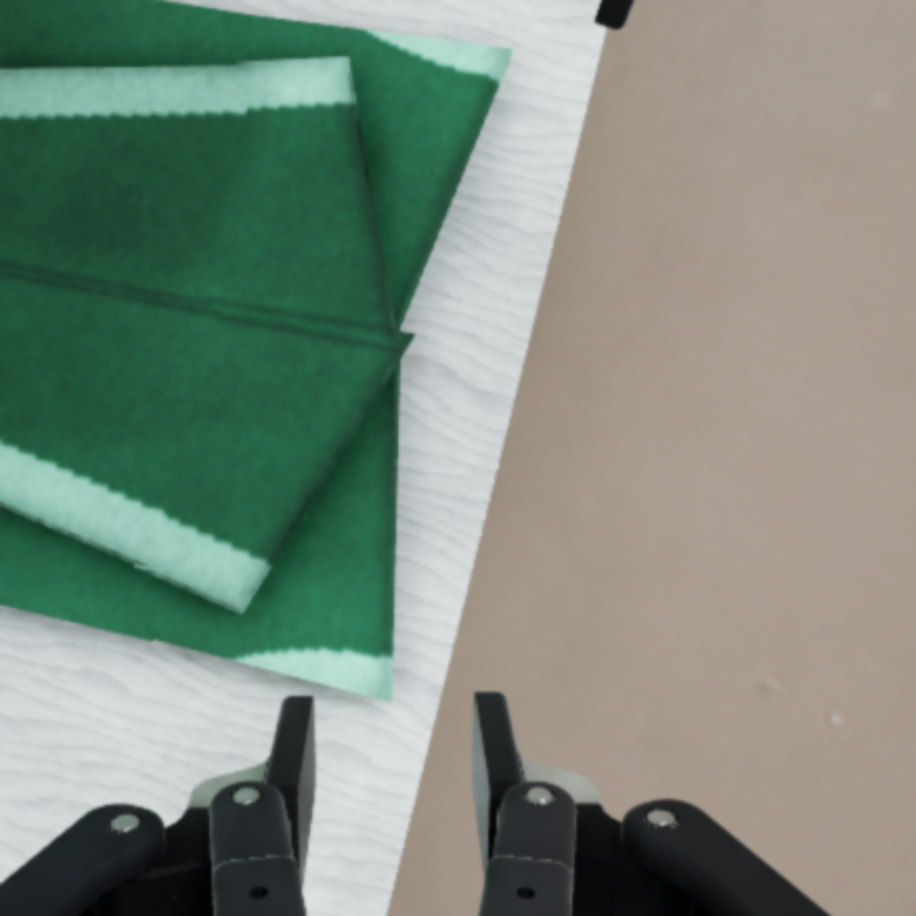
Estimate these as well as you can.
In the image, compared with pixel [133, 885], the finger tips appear higher.
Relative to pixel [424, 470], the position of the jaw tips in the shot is lower.
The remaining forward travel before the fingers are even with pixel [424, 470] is 0.072 metres.
